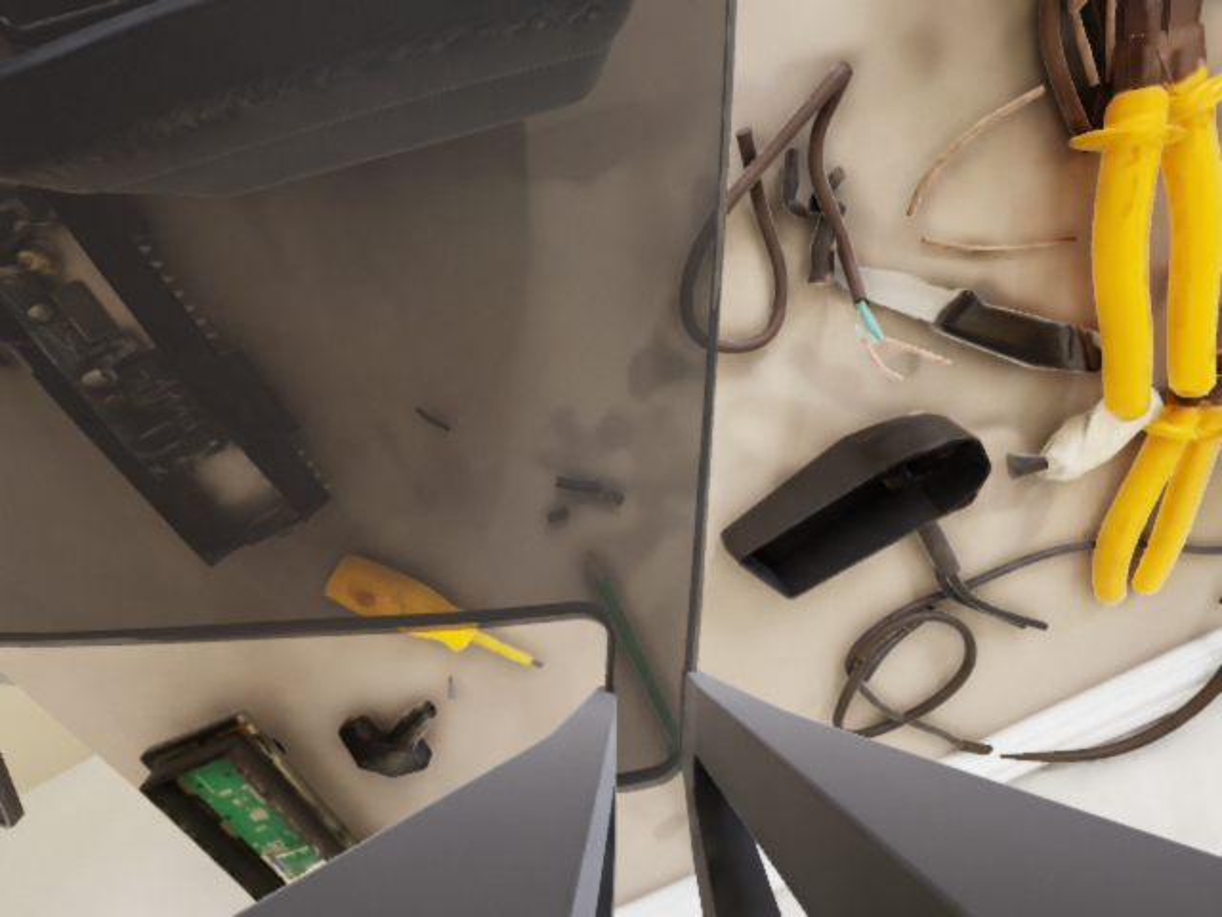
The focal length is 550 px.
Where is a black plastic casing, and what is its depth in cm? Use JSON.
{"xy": [823, 511], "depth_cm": 28.8}
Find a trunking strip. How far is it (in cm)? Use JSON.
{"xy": [1087, 738], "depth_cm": 34.9}
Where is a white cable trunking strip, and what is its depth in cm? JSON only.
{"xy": [1096, 702], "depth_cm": 34.4}
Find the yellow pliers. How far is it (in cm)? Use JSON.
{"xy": [1194, 444], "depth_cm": 27.7}
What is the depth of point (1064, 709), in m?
0.35
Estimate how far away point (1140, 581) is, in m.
0.32
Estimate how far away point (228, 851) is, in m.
0.30
